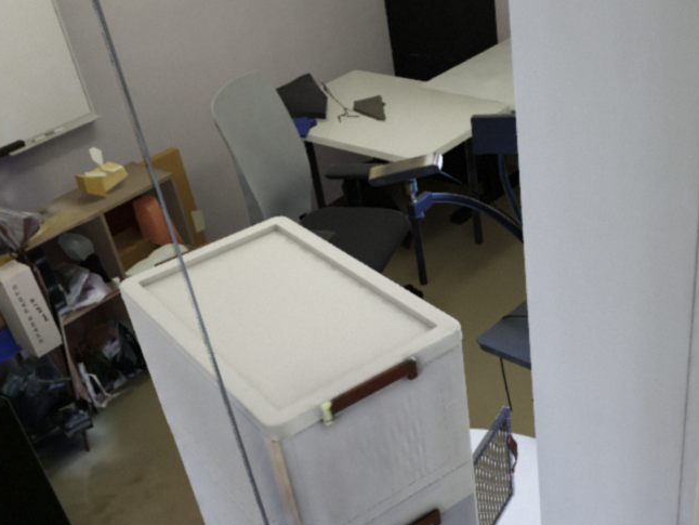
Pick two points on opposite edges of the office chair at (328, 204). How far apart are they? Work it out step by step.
Actual size ≈ 83.2 cm
Edges: (210, 114), (393, 253)
Apparent size = sqrt((393 - 210)^2 + (253 - 114)^2) = 230 px
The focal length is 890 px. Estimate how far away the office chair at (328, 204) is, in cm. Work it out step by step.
Distance = focal length * actual size / apparent size = 890 * 83.2 / 230 = 321.9 cm
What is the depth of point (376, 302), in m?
1.231
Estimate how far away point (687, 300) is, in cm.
67.3
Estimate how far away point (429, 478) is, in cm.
122.9
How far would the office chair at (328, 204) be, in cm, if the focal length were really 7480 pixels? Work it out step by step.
Distance = focal length * actual size / apparent size = 7480 * 83.2 / 230 = 2705.8 cm
